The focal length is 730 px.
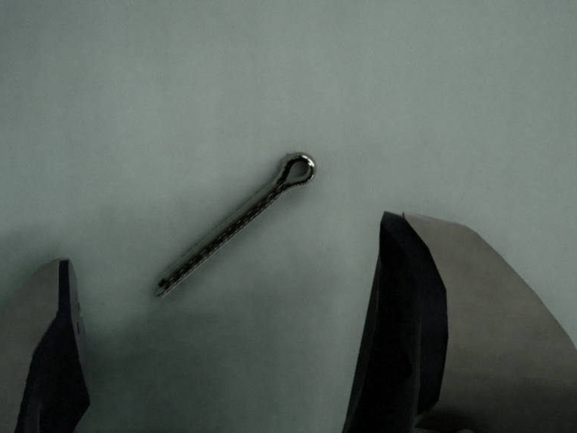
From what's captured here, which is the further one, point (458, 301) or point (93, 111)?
point (93, 111)

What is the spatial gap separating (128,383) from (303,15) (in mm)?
81

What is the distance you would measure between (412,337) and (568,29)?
7.1 centimetres

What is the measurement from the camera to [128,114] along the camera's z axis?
0.431ft

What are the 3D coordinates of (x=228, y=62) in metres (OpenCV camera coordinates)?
(-0.011, -0.028, 0.129)

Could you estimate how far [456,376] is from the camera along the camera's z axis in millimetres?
80

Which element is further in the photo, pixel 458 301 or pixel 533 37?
pixel 533 37

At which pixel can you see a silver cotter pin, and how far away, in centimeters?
(261,201), 13.5 centimeters

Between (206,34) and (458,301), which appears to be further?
(206,34)

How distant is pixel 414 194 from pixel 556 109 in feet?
0.098

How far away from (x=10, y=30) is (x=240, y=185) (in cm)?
4.9

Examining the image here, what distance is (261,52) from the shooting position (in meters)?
0.129

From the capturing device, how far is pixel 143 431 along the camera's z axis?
152 mm

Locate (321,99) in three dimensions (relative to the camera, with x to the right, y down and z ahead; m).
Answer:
(0.006, -0.021, 0.133)

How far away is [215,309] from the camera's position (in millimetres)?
144

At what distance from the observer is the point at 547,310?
8.4 cm

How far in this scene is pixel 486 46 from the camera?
0.431 feet

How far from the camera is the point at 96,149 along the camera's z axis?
0.436ft
